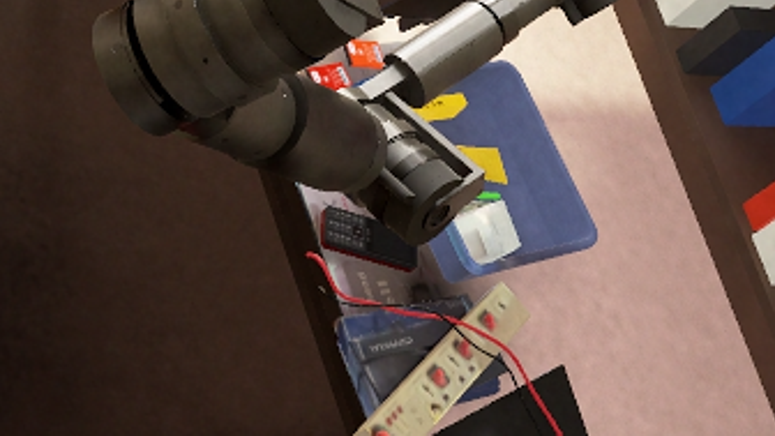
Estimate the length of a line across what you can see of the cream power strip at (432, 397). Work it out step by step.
Actual span ≈ 5.3 cm
Endpoints: (408, 374), (447, 410)
Span in the image = √((447 − 408)² + (410 − 374)²) = 53 px
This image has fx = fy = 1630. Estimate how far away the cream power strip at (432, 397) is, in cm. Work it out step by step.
Depth = focal length × actual span ÷ span in the image = 1630 × 5.3 ÷ 53 = 163.0 cm
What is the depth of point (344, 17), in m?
1.071
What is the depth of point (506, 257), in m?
1.850
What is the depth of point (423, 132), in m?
1.467
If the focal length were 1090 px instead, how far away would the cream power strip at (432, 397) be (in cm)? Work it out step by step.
Depth = focal length × actual span ÷ span in the image = 1090 × 5.3 ÷ 53 = 109.0 cm
